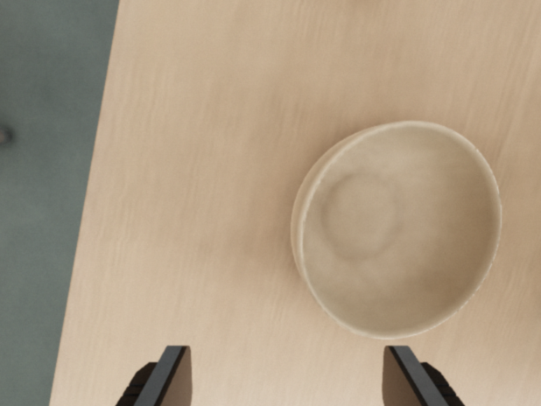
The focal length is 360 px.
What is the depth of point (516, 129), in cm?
22.5
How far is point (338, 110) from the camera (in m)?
0.20
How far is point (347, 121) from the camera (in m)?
0.20
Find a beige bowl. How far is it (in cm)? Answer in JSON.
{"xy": [379, 258], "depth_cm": 20.9}
